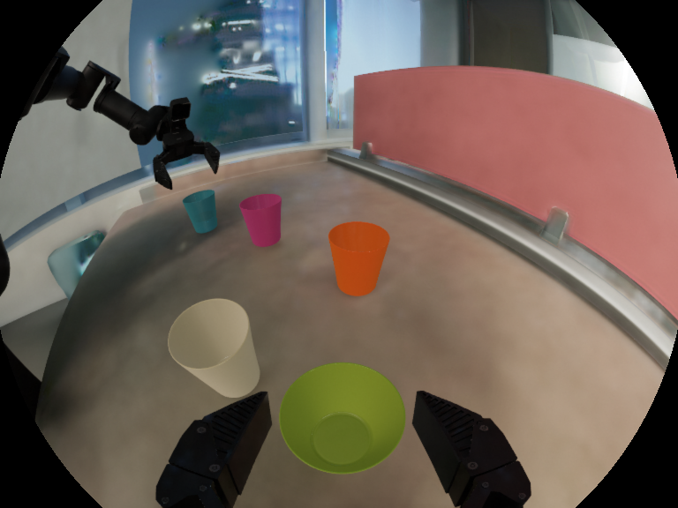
Q: How long would a straight line from the teal plastic cup at (201, 214) to the surface at (255, 443) be?
A: 48.8cm
Q: the pink plastic cup at (266, 234) further than 80cm from cam
(yes/no)
A: no
Q: camera to the orange plastic cup at (350, 259) distance pls
A: 28.6cm
